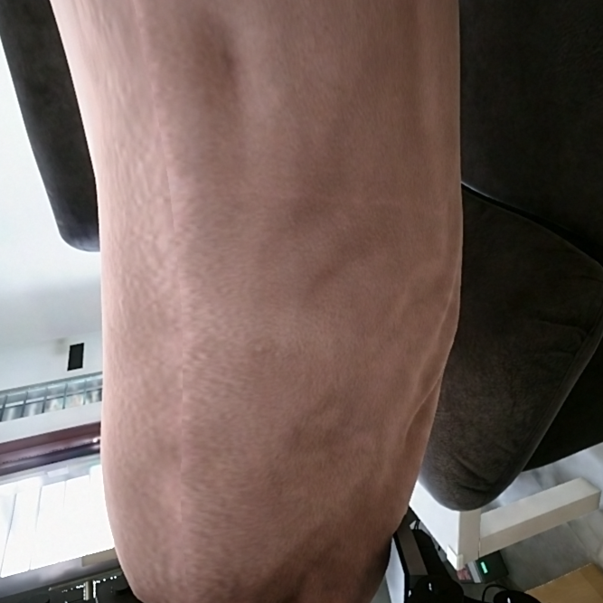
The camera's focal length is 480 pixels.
<question>what depth is point (x=26, y=592) at
Report lengths in meters. Leave out the unit.</question>
<answer>1.085</answer>
<question>How far back from the lens is point (x=281, y=36)? Report lengths in meters. Leave out the unit.</question>
<answer>0.118</answer>
<question>Depth estimate for point (x=503, y=475), please. Report lengths in meters. Leave out the unit.</question>
<answer>0.414</answer>
<question>How long would a straight line from point (x=234, y=403) to the white side table @ (x=474, y=532) be? Report lengths in meters. Leave out the unit.</question>
<answer>0.910</answer>
<question>Not the pixel distance, the real one: how far is point (x=296, y=589) from point (x=522, y=450)? Report lengths in meters. Leave out the unit.</question>
<answer>0.341</answer>
<question>Need depth of the white side table @ (x=474, y=532) from the camera. Report lengths in meters. Leave out the unit.</question>
<answer>0.866</answer>
<question>distance camera point (x=296, y=589)
Report lengths in meters. Leave out the unit.</question>
<answer>0.124</answer>
<question>Using depth, how far is point (x=564, y=119) from point (x=503, y=475)? Report lengths in meters. Leave out the unit.</question>
<answer>0.302</answer>
